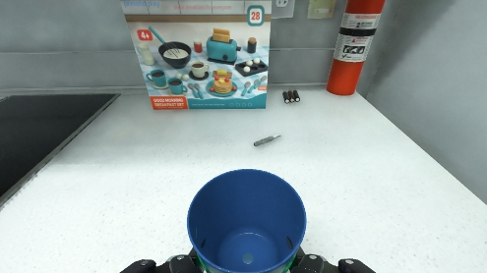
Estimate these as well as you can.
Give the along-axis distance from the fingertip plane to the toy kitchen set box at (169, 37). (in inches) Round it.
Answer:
9 in
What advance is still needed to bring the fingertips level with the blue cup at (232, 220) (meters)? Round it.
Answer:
0.02 m
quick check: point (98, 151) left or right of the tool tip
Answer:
left
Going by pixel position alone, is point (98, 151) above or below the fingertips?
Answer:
above
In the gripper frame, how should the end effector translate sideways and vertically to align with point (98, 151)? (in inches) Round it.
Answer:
11 in left, 4 in up
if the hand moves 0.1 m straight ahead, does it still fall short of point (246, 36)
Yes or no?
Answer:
yes
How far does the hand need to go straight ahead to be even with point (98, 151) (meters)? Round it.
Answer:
0.21 m
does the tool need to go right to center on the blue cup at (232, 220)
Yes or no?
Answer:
no
